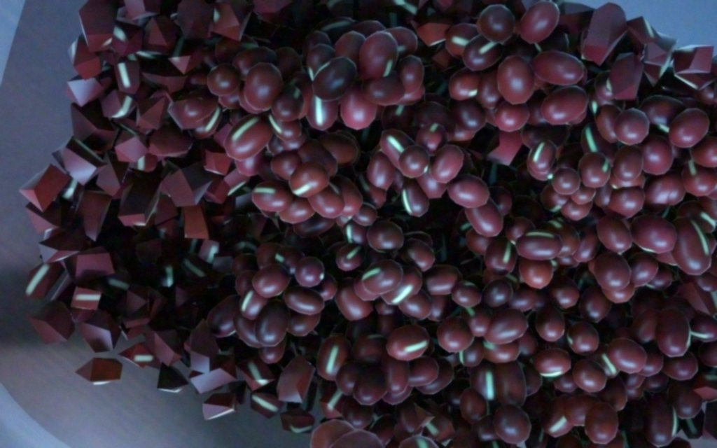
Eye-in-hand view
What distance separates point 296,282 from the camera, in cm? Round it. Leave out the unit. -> 15
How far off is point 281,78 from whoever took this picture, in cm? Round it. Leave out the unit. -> 13
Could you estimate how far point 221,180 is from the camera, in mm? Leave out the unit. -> 153
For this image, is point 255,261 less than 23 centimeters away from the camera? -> yes
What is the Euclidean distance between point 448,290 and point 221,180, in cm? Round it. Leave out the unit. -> 5
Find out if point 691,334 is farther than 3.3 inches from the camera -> yes
